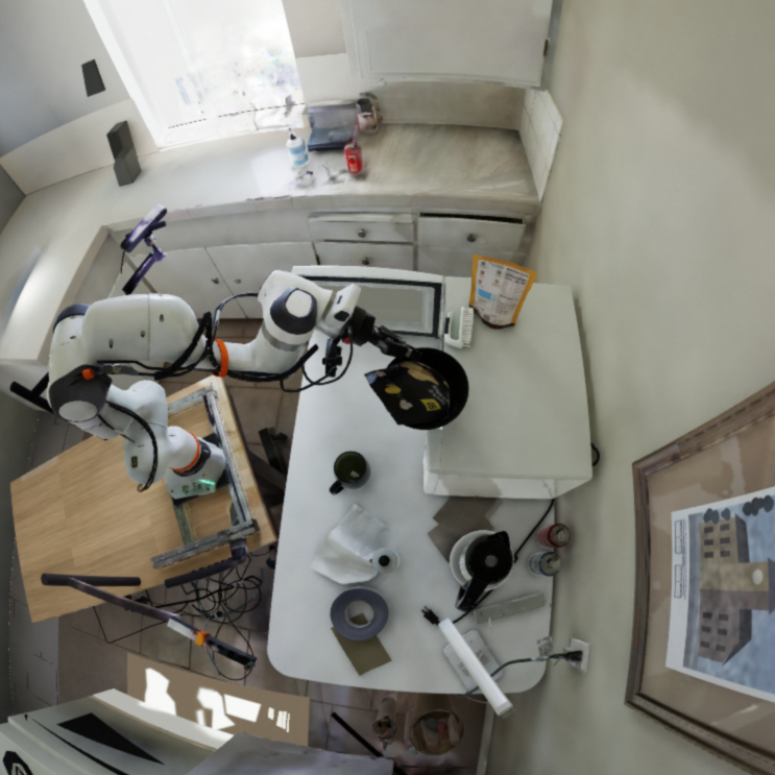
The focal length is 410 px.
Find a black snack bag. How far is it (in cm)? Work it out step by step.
Location: (397, 384)
Edges: (400, 361), (420, 423)
Size in the image = sqrt((420 - 400)^2 + (423 - 361)^2) = 65 px
Physical size: about 13.9 cm
Depth = focal length * physical size / size in the image = 410 * 13.9 / 65 = 87.7 cm
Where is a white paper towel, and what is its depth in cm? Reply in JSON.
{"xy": [344, 546], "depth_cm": 106.4}
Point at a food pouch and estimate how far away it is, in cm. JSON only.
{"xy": [503, 289], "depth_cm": 87.6}
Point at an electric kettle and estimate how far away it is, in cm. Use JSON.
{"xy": [487, 559], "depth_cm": 85.3}
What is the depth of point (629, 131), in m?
0.600
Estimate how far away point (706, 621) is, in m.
0.370
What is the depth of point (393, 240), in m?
1.567
